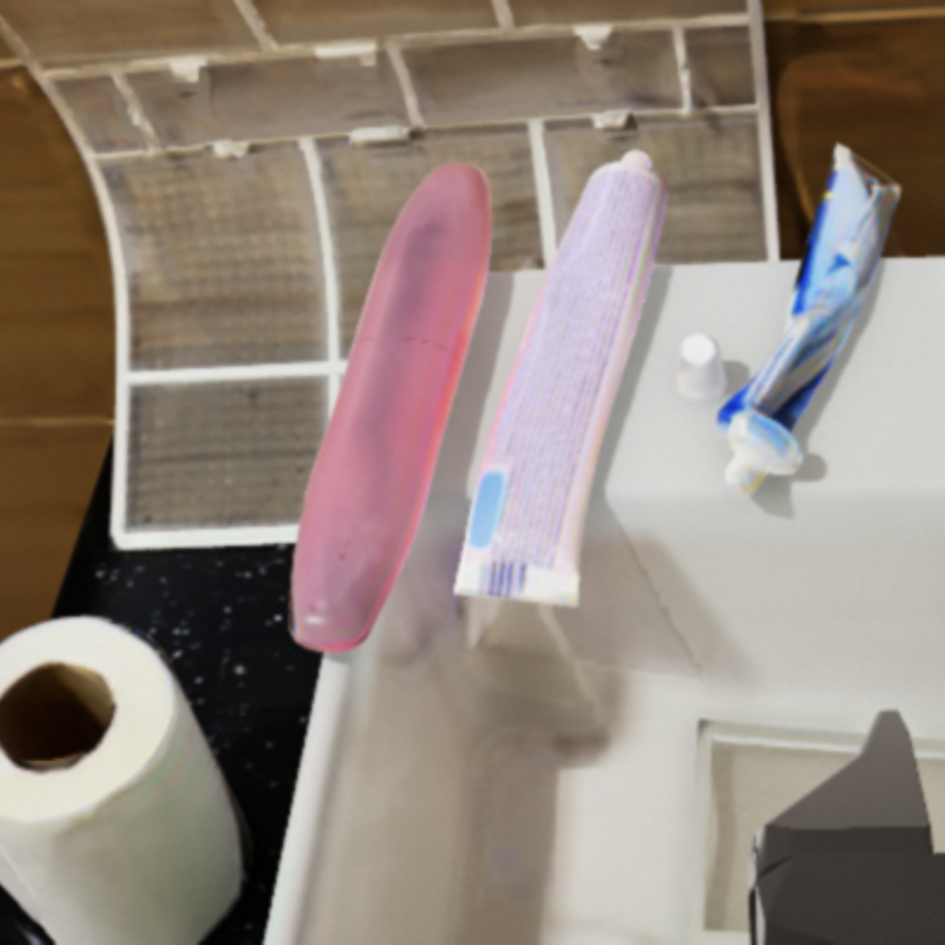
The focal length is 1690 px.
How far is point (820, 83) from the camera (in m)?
0.641
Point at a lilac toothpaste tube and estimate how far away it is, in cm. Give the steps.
Location: (554, 478)
Edge pixels: (512, 364), (618, 387)
Size in pixels = √((618 − 512)² + (387 − 364)²) = 108 px
Physical size ≈ 3.4 cm
Depth = focal length × physical size / size in pixels = 1690 × 3.4 / 108 = 53.2 cm
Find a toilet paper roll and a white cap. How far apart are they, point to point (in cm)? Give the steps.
Toilet paper roll: at (109, 809), depth ≈ 49.6 cm
White cap: at (700, 362), depth ≈ 50.7 cm
Gap in the image plane ≈ 21.8 cm
Depth gap = 50.7 − 49.6 = 1.1 cm
Total distance = √(gap in the image plane² + depth gap²) = √(21.8² + 1.1²) = 21.8 cm
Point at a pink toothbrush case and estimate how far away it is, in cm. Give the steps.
Location: (346, 584)
Edge pixels: (309, 479), (422, 511)
Size in pixels = √((422 − 309)² + (511 − 479)²) = 117 px
Physical size ≈ 3.4 cm
Depth = focal length × physical size / size in pixels = 1690 × 3.4 / 117 = 49.1 cm
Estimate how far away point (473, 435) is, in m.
0.520
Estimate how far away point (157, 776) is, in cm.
50.5
